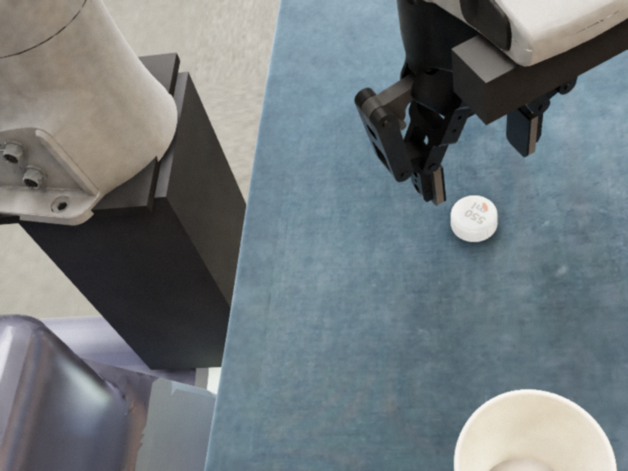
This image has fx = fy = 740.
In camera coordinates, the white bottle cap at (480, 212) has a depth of 516 millimeters.
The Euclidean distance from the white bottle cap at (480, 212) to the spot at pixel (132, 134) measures 274 millimeters.
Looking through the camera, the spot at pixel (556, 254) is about 503 millimeters away.
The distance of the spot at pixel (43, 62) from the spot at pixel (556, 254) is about 372 millimeters.
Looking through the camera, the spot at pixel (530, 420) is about 392 millimeters away.
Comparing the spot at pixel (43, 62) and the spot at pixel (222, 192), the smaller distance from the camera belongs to the spot at pixel (43, 62).
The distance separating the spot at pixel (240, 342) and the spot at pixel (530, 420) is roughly 203 millimeters.
